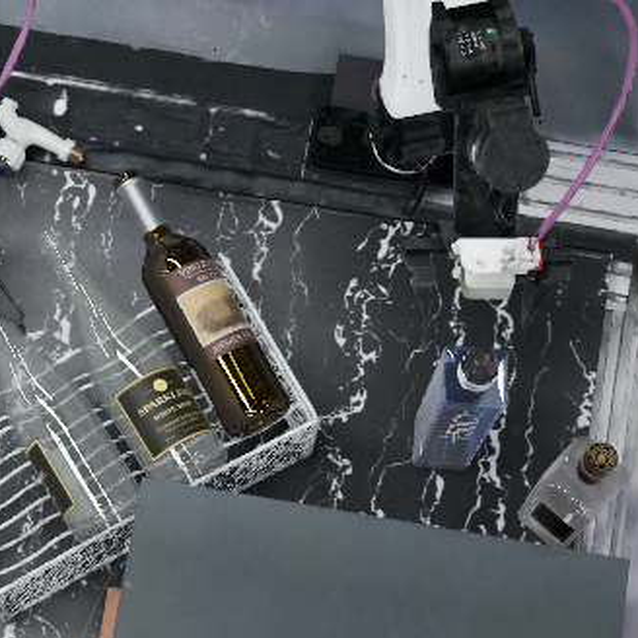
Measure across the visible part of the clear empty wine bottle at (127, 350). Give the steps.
Real size: about 7.5 cm
Edges: (88, 375), (153, 335)
Size in pixels = sqrt((153 - 88)^2 + (375 - 335)^2) = 76 px
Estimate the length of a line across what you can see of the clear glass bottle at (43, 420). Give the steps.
Real size: about 8.0 cm
Edges: (15, 437), (85, 396)
Size in pixels = sqrt((85 - 15)^2 + (437 - 396)^2) = 81 px
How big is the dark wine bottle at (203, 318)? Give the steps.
Real size: about 29.9 cm
Edges: (122, 173), (264, 427)
Size in pixels = sqrt((264 - 122)^2 + (427 - 173)^2) = 291 px
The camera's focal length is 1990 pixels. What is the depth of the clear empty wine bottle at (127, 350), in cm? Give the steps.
Depth = focal length * real size / size in pixels = 1990 * 7.5 / 76 = 196.4 cm
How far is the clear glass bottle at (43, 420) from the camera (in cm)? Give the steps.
Depth = focal length * real size / size in pixels = 1990 * 8.0 / 81 = 196.5 cm
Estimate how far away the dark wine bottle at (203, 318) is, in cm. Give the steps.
Depth = focal length * real size / size in pixels = 1990 * 29.9 / 291 = 204.5 cm
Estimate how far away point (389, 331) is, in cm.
212.6
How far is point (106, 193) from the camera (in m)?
2.180
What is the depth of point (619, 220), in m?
2.153
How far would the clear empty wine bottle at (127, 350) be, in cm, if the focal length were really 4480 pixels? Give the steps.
Depth = focal length * real size / size in pixels = 4480 * 7.5 / 76 = 442.1 cm
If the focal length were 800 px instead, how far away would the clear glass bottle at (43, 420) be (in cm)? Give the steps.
Depth = focal length * real size / size in pixels = 800 * 8.0 / 81 = 79.0 cm
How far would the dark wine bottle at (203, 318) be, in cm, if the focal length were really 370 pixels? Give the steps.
Depth = focal length * real size / size in pixels = 370 * 29.9 / 291 = 38.0 cm
